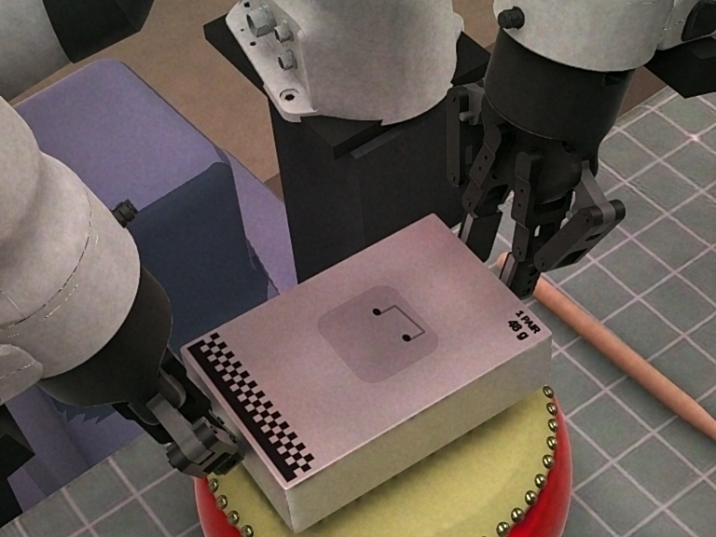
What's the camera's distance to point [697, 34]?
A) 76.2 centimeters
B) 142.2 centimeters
A
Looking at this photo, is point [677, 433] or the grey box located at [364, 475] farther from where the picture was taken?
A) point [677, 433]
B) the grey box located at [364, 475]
A
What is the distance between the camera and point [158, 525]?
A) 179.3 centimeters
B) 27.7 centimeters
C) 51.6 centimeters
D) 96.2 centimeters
D
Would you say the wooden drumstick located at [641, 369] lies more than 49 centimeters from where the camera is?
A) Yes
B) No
A
